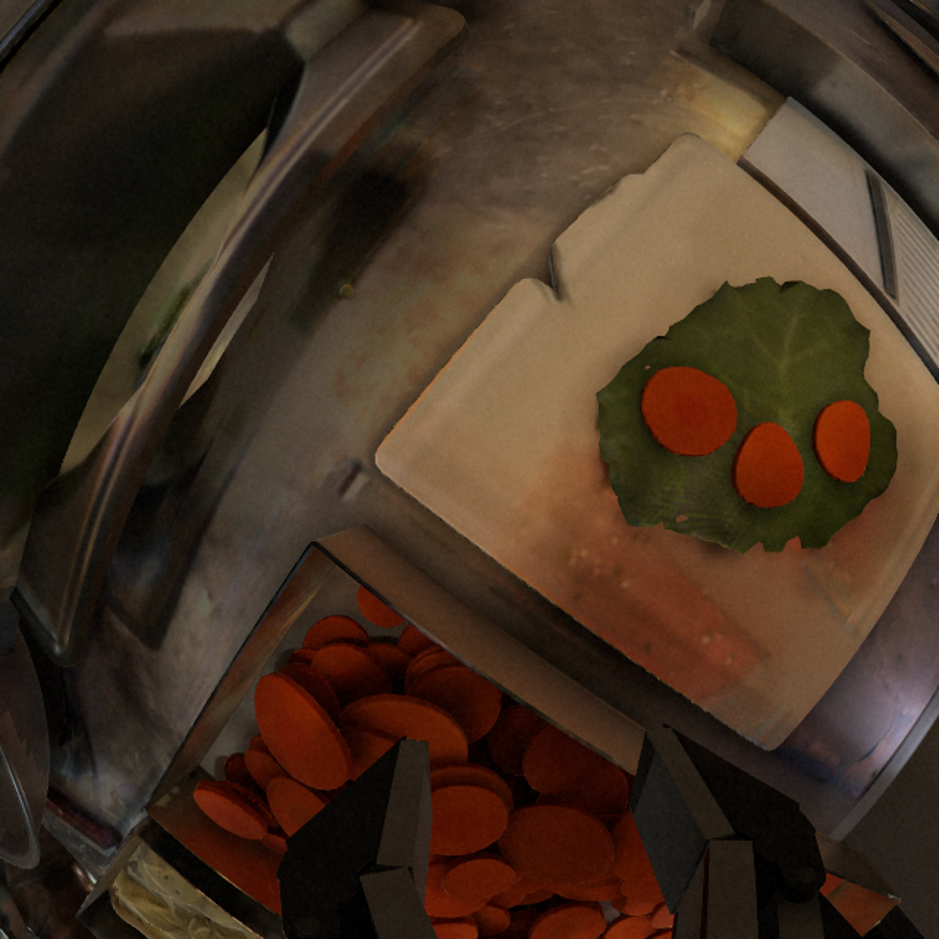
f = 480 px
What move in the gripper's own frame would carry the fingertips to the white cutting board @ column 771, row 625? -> Right 10.3cm, up 0.6cm and forward 5.8cm.
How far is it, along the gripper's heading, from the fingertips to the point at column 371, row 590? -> 3.5cm.
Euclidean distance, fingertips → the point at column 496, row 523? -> 8.7cm.
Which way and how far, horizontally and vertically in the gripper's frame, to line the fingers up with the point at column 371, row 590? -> Left 4.3cm and up 3.6cm.
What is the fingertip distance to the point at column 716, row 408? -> 13.0cm.
